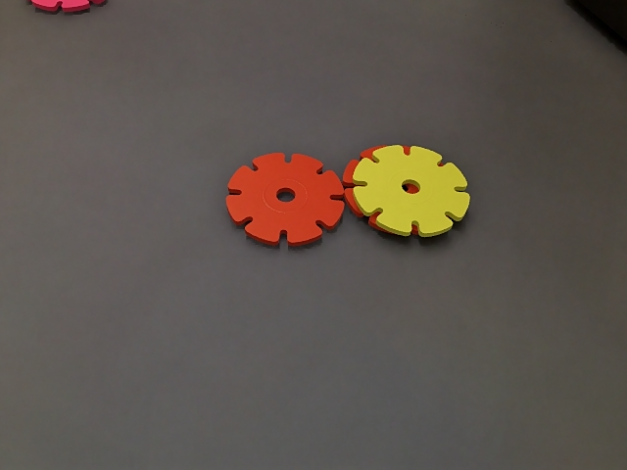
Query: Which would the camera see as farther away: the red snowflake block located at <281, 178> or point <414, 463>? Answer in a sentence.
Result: Checking the red snowflake block located at <281, 178> against point <414, 463>, the farther from the camera turns out to be the red snowflake block located at <281, 178>.
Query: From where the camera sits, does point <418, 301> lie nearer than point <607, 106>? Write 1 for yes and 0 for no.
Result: 1
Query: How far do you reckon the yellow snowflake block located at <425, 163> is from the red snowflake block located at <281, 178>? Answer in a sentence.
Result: The actual distance between the yellow snowflake block located at <425, 163> and the red snowflake block located at <281, 178> is close to 4.3 centimetres.
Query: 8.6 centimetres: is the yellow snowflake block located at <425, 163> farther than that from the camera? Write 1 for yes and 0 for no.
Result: 1
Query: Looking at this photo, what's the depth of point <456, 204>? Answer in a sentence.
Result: As far as I can tell, point <456, 204> is 15.5 centimetres from the camera.
